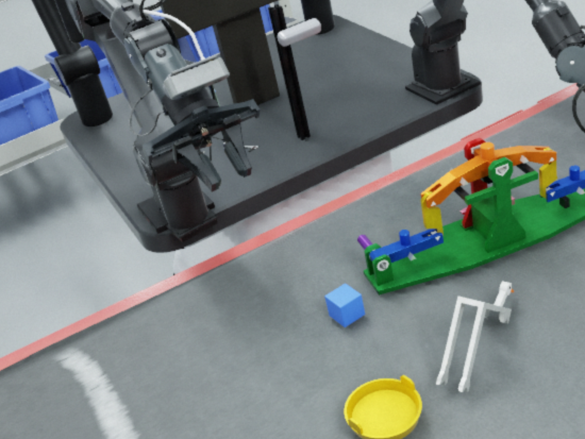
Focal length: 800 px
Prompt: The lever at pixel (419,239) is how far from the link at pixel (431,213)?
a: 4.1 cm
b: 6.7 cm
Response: a

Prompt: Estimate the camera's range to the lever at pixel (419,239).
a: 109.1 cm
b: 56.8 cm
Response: a

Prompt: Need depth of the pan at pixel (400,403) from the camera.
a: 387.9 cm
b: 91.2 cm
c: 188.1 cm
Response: b

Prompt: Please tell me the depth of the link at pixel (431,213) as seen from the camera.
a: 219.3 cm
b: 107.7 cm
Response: b

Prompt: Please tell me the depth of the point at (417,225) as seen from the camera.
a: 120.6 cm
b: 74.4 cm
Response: a

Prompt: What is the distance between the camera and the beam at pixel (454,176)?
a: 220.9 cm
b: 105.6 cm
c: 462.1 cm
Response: b

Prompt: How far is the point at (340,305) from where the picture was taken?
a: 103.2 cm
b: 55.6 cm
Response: a

